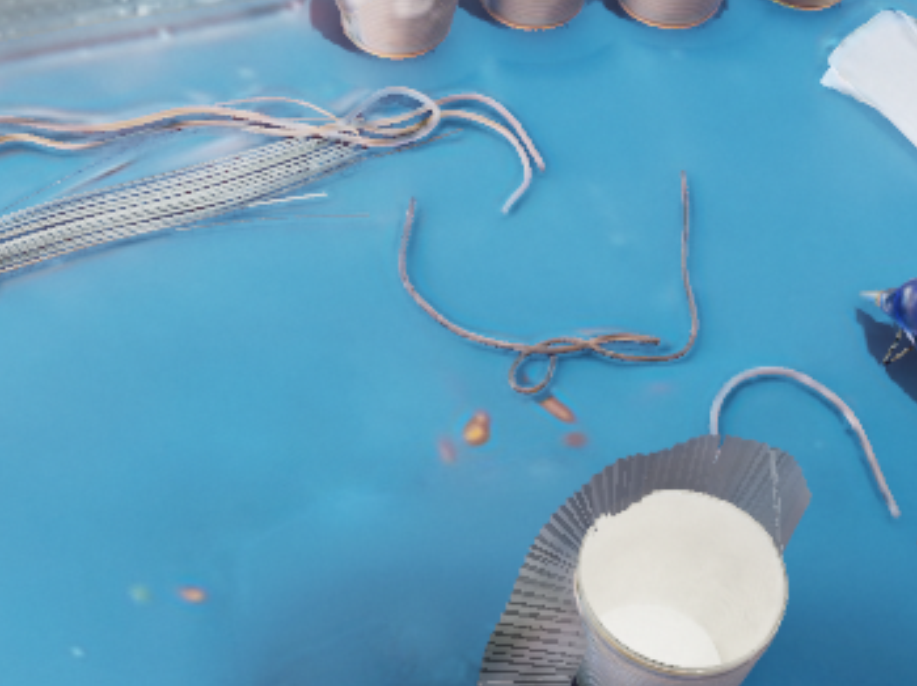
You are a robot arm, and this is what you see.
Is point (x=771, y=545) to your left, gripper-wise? No.
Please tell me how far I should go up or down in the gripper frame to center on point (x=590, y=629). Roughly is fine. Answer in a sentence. The gripper's vertical error to point (x=590, y=629), expressed in its own frame, is 8 inches down.
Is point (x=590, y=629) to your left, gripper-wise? No.
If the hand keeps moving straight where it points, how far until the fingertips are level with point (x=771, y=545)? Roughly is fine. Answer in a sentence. Along where the gripper points, the separation between its tips and point (x=771, y=545) is 15 inches.
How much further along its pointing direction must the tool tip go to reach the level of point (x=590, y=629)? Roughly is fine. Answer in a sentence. In the gripper's forward direction, the gap from the tips to point (x=590, y=629) measures 14 inches.
